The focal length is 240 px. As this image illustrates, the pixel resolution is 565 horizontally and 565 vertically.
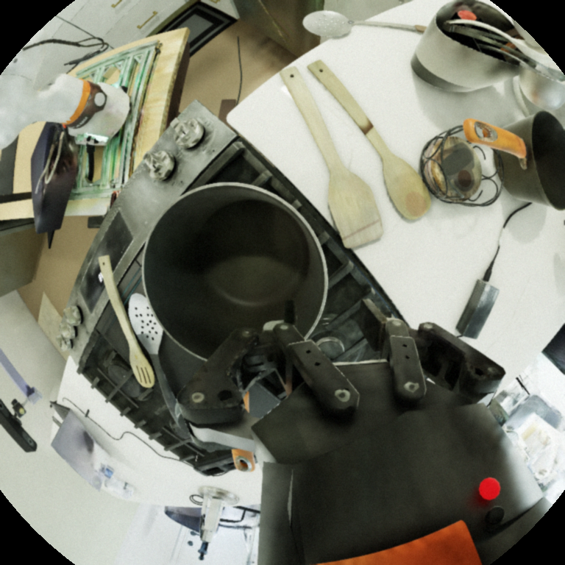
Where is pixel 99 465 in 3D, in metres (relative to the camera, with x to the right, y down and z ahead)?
(-0.813, 0.813, 0.628)

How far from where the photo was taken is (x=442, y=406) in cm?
6.5

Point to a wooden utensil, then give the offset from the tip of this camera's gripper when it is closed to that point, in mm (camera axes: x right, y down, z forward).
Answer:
(347, 210), offset (63, -127, 161)

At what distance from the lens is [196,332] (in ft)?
0.913

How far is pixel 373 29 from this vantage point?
228 mm

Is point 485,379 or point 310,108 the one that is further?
point 310,108

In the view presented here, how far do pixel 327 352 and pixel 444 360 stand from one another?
333 millimetres

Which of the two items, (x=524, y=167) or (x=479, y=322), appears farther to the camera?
(x=479, y=322)

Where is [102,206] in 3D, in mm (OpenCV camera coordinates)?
(-537, -227, 556)

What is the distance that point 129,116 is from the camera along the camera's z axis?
1.465 ft

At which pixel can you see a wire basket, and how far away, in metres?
(442, 143), 0.224 metres

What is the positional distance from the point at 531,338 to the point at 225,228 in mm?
783

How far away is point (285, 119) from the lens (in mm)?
305

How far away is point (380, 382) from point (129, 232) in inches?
18.00

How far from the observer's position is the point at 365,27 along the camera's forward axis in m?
0.228

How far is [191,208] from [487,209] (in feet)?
1.570

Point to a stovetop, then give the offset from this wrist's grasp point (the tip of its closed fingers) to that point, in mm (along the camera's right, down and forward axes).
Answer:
[86,354], offset (-540, 165, 290)

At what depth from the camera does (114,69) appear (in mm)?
407

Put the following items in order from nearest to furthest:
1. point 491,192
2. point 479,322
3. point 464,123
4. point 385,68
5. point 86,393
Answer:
point 464,123, point 385,68, point 491,192, point 479,322, point 86,393

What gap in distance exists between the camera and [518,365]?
413mm
